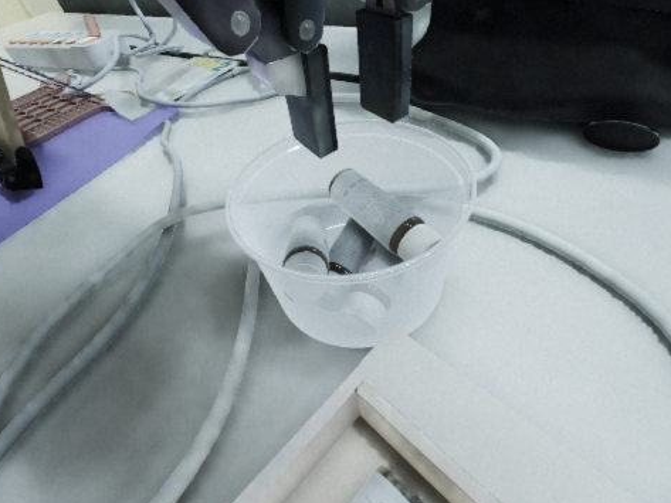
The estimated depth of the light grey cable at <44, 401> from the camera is 185 mm.
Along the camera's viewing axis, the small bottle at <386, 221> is 184 mm out.
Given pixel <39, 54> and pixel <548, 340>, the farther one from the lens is pixel <39, 54>.
